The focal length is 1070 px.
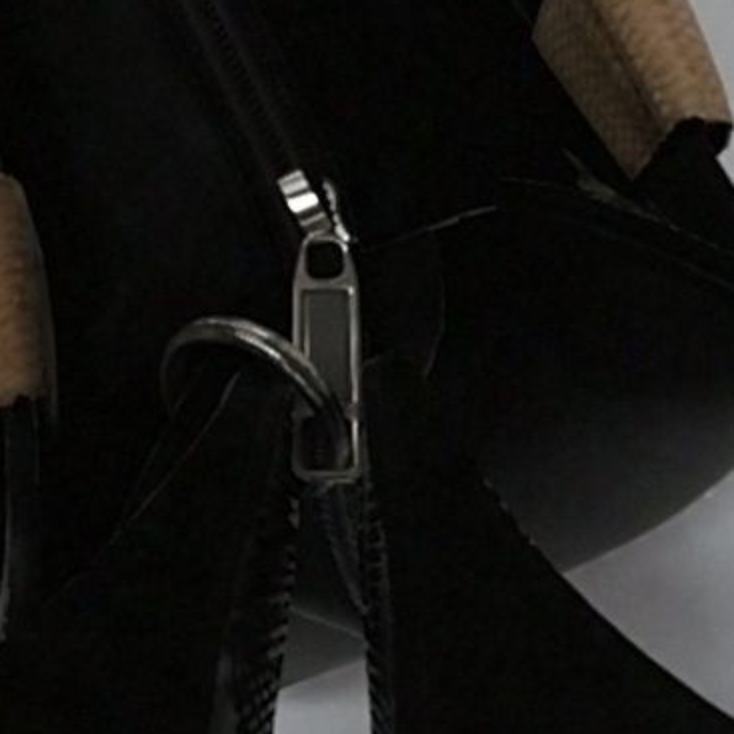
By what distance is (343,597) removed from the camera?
176 mm

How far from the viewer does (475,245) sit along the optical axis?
0.440 ft

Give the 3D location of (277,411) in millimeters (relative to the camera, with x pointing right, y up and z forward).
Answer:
(-9, -4, 105)

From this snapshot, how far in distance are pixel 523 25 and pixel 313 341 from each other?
56 mm

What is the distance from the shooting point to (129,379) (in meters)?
0.127

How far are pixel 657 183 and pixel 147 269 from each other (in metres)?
0.066

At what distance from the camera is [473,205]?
125 mm

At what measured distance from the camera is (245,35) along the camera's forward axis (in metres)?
0.126

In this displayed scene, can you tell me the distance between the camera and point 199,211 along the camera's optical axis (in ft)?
0.401

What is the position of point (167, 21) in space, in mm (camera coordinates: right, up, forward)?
(-24, 42, 126)

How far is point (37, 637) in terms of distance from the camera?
73mm

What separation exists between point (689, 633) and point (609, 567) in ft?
0.086

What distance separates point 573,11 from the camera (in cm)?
12.6

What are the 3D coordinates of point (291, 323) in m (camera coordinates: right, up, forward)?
(-0.009, 0.005, 0.125)

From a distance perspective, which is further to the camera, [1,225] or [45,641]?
[1,225]

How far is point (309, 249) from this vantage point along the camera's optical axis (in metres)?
0.123

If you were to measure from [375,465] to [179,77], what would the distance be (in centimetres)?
5.7

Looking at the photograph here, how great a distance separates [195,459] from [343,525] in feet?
0.211
